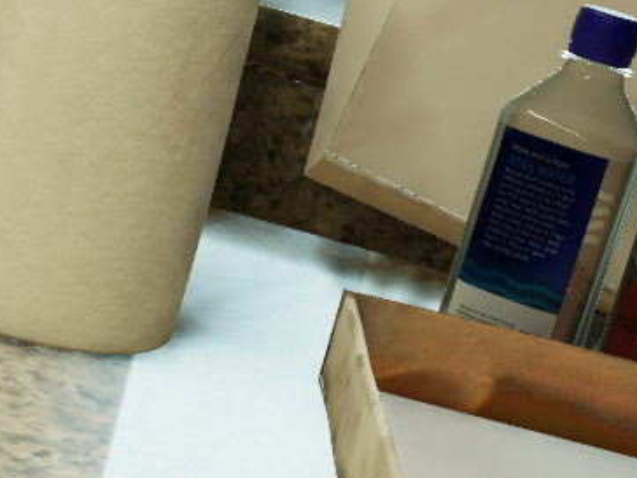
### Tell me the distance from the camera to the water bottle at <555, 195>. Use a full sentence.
The range from the camera to the water bottle at <555, 195> is 936 millimetres.

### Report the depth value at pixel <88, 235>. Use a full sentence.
The distance between the lens and pixel <88, 235> is 837 millimetres.

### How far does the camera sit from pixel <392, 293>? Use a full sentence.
The distance between the camera and pixel <392, 293> comes out to 1119 millimetres.

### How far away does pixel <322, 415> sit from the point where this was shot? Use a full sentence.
Measured from the camera, pixel <322, 415> is 869 millimetres away.

